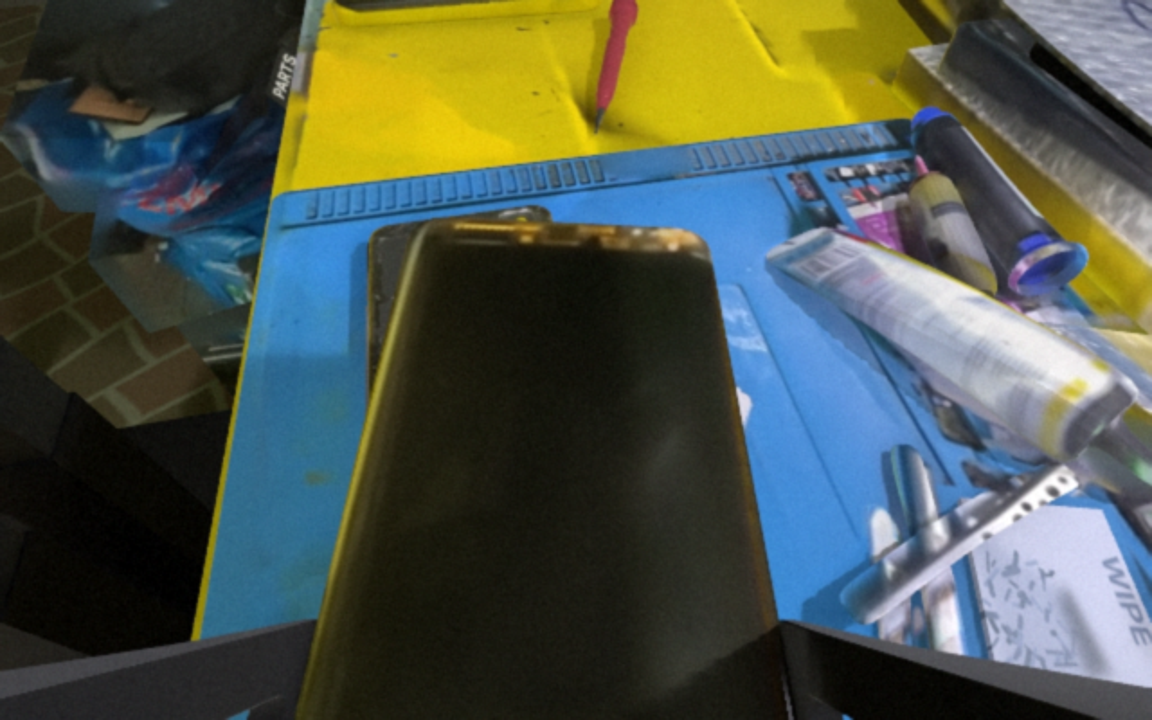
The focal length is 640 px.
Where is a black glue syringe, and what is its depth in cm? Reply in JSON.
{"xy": [1034, 270], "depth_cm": 24.3}
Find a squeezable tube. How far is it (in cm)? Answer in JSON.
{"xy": [1026, 353], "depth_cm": 20.0}
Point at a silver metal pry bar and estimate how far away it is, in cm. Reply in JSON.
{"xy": [936, 609], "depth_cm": 17.4}
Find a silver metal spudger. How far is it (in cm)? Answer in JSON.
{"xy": [963, 526], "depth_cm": 18.7}
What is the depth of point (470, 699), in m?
0.104
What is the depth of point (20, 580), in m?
0.341
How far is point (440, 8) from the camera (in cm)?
38.2
